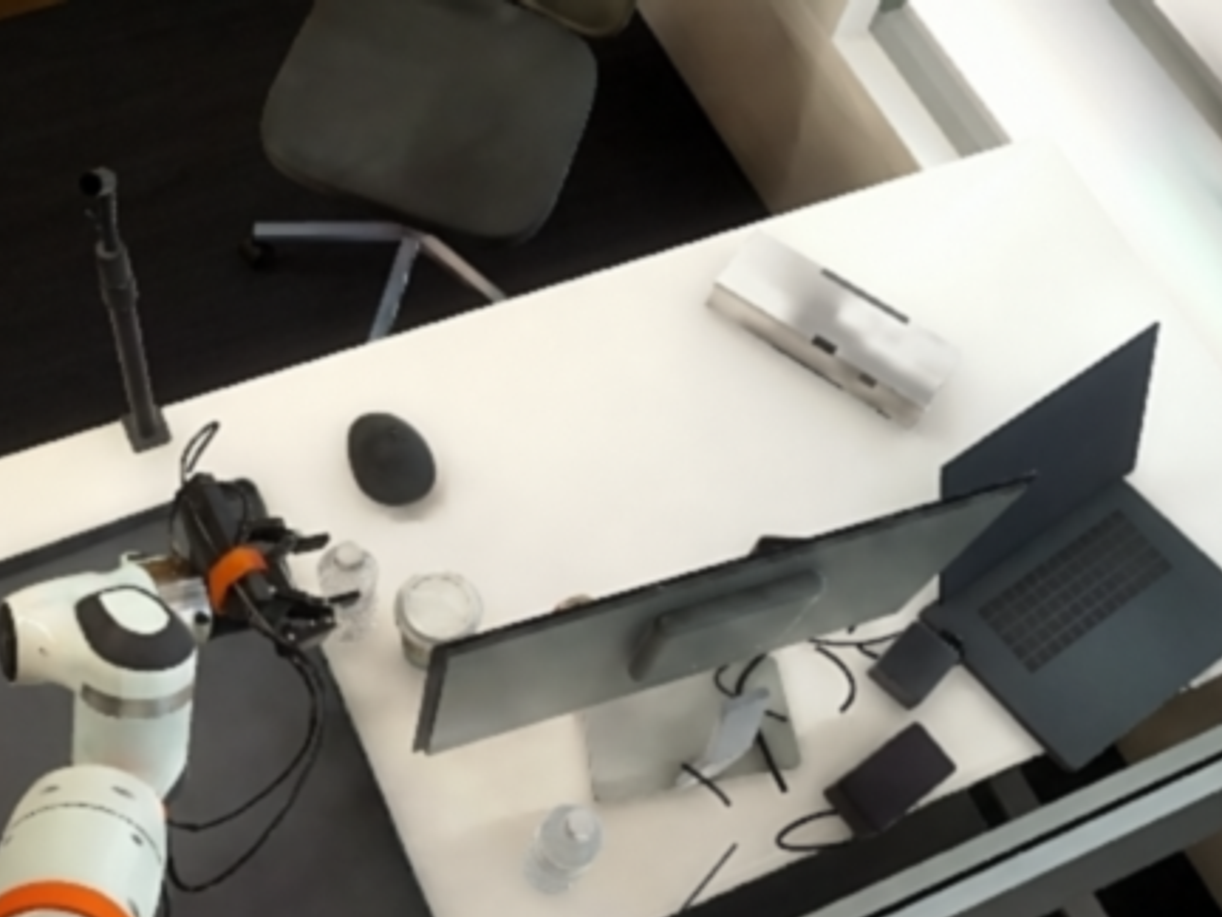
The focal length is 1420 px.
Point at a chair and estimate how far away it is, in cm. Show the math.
Pixel: (465, 120)
Endpoints: (277, 78), (557, 193)
Apparent size = sqrt((557 - 277)**2 + (193 - 78)**2) = 303 px
Physical size ~ 48.0 cm
Distance from the camera = focal length * physical size / apparent size = 1420 * 48.0 / 303 = 225.0 cm
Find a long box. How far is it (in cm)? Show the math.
Pixel: (833, 346)
Endpoints: (729, 263), (936, 391)
Apparent size = sqrt((936 - 729)**2 + (391 - 263)**2) = 243 px
Physical size ~ 29.7 cm
Distance from the camera = focal length * physical size / apparent size = 1420 * 29.7 / 243 = 173.6 cm
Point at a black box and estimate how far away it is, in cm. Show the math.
Pixel: (909, 774)
Endpoints: (843, 818), (936, 744)
Apparent size = sqrt((936 - 843)**2 + (818 - 744)**2) = 119 px
Physical size ~ 12.7 cm
Distance from the camera = focal length * physical size / apparent size = 1420 * 12.7 / 119 = 151.5 cm
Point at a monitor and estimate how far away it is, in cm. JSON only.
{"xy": [753, 604], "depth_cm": 122.7}
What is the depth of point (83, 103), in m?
2.81
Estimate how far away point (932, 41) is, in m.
2.39
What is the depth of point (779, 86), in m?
2.65
